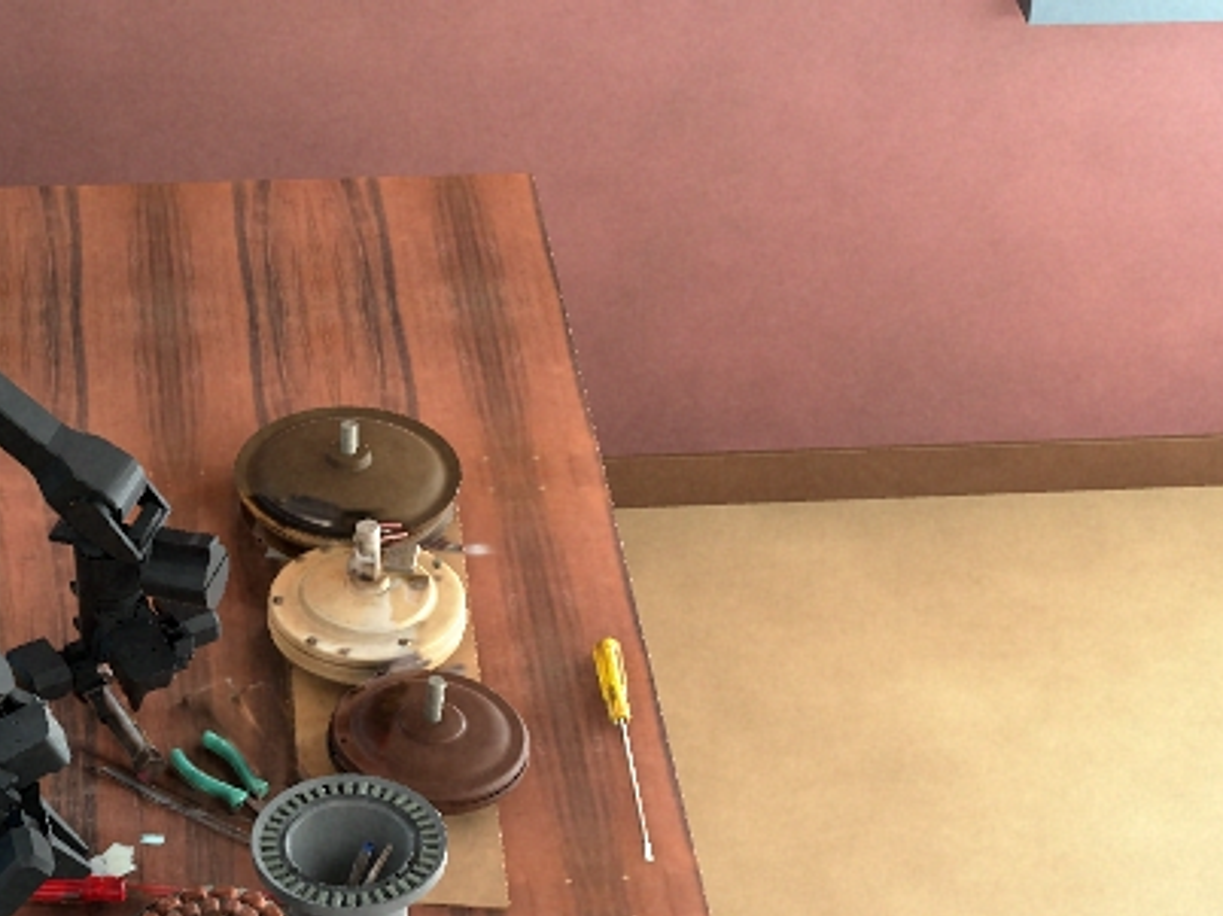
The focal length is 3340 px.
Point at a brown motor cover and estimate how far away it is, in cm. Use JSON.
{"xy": [384, 734], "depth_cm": 296.6}
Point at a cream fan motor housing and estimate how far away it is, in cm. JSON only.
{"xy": [369, 604], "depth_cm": 309.5}
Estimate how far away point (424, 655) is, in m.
3.077
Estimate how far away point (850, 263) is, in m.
4.417
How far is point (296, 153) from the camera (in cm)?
417.9
